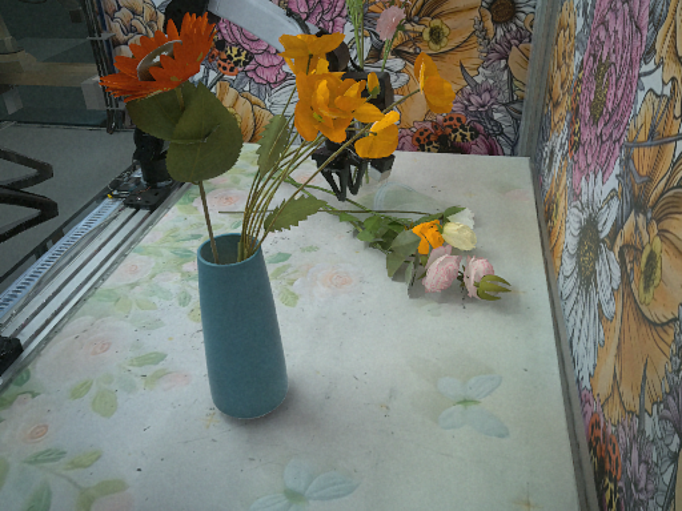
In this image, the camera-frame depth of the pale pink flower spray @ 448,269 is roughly 34.9 in.
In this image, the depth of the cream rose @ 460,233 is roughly 38.6 in.
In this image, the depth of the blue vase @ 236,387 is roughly 27.1 in.
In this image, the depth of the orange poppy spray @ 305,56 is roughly 23.7 in.
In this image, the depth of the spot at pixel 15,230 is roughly 21.3 in.
